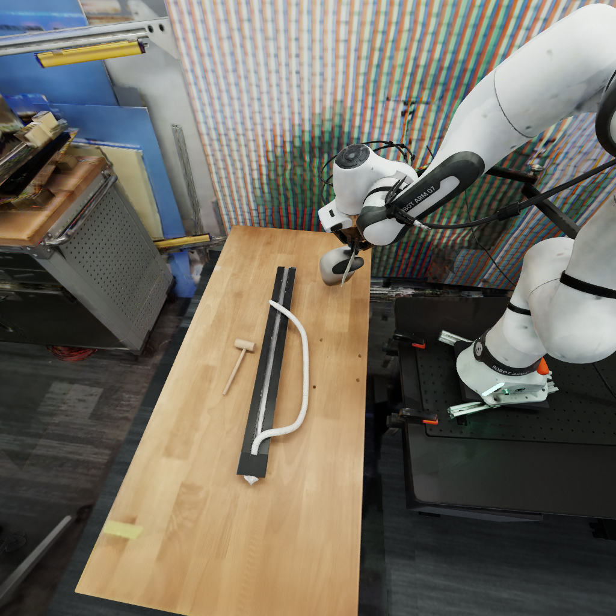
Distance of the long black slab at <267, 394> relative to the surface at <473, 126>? 28.7 inches
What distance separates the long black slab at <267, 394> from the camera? 33.3 inches
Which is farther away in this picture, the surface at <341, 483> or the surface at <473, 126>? the surface at <341, 483>
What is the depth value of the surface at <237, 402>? 35.0 inches
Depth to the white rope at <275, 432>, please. 30.4 inches
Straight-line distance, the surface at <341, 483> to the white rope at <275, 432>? 8.2 inches
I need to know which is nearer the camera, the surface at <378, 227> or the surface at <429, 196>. the surface at <429, 196>
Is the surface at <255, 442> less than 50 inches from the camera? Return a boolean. true
